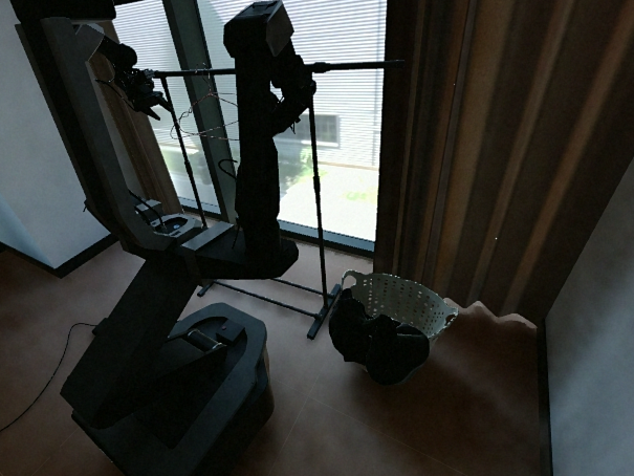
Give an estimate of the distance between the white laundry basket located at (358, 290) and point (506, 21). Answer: 1.05 metres
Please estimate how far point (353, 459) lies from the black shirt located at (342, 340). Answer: 0.39 metres
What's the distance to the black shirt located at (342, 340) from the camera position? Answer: 1.20 metres
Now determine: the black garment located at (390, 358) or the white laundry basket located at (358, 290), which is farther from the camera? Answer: The white laundry basket
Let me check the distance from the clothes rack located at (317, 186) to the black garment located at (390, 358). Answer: 0.65 metres
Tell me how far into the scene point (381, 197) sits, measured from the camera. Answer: 1.43 metres
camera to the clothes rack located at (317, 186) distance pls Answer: 1.20 metres
